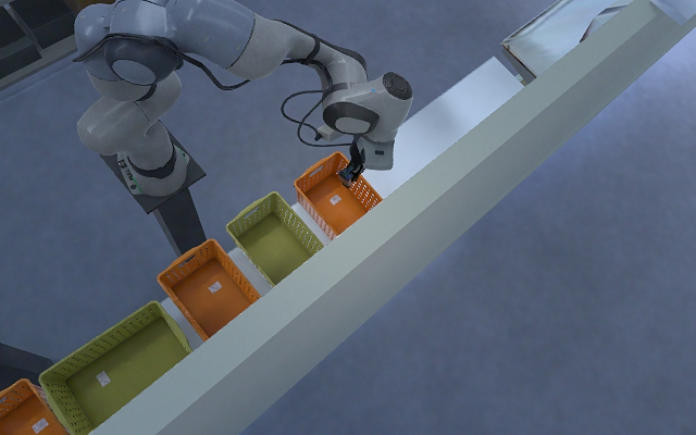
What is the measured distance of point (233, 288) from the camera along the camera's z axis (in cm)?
137.0

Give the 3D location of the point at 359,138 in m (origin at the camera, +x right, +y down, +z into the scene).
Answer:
(0.025, -0.170, 1.130)

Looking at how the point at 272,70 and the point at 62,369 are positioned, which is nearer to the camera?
the point at 272,70

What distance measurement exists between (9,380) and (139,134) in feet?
3.85

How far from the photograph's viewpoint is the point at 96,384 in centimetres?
120.2

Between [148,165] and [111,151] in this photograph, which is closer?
[111,151]

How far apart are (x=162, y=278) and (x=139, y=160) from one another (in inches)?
11.63

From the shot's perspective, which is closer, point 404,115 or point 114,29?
point 114,29

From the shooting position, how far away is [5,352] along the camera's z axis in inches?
69.00

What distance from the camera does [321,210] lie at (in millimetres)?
1484

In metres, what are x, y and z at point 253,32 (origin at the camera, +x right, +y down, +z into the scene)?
(-0.156, -0.308, 0.871)

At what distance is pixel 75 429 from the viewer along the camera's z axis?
3.557 feet

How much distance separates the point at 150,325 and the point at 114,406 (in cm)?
19.1

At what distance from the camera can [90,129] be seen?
1091mm

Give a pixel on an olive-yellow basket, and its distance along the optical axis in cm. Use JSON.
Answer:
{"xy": [261, 249], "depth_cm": 141.7}

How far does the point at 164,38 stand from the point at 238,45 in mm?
116

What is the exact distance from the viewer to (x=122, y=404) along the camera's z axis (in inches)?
47.15

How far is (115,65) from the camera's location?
0.84 metres
